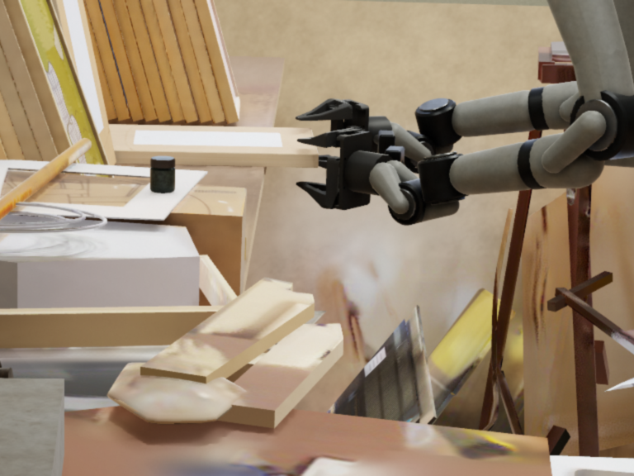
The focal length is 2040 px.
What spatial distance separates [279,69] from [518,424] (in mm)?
784

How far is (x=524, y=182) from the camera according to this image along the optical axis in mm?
2586

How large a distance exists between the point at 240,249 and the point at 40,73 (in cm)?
43.1

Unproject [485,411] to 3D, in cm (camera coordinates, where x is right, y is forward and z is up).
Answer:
(31.1, 375.6, -32.0)

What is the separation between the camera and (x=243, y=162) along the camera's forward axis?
2.820 meters

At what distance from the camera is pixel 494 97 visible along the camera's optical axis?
305.1 centimetres

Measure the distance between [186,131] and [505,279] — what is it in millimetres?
931

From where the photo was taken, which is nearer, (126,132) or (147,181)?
(147,181)

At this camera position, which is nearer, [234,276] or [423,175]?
[234,276]

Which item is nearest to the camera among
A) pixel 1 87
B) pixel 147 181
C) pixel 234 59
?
pixel 147 181

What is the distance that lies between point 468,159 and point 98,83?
517 mm

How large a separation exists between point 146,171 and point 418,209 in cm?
58.3

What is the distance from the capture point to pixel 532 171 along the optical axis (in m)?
2.567

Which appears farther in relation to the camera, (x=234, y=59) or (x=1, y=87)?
(x=234, y=59)

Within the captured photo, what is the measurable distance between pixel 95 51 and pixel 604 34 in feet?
3.052

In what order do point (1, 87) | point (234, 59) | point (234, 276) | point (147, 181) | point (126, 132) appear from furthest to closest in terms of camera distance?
point (234, 59), point (126, 132), point (1, 87), point (147, 181), point (234, 276)

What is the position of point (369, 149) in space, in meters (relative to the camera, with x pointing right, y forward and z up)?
(0.072, 2.812, 0.122)

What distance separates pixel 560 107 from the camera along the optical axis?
298.5cm

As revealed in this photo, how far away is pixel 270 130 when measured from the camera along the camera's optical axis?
299.0 cm

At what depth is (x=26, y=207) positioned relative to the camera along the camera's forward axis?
2.031 m

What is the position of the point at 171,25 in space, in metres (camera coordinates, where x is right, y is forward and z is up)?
(-0.222, 3.101, 0.323)

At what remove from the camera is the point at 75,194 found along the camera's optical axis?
2106mm

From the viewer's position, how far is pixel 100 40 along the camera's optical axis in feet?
10.201
